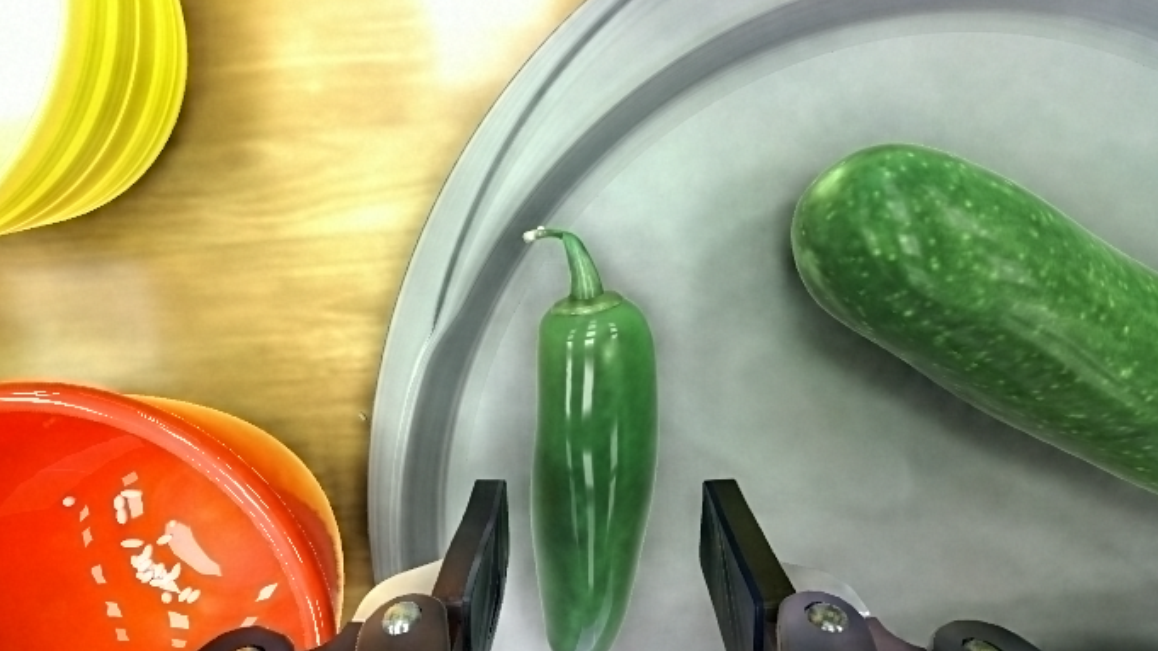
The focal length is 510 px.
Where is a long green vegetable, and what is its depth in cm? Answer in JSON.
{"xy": [973, 264], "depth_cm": 9.9}
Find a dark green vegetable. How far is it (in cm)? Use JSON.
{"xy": [602, 361], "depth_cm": 11.5}
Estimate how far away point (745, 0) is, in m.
0.127
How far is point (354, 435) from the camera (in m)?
0.152
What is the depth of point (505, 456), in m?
0.151
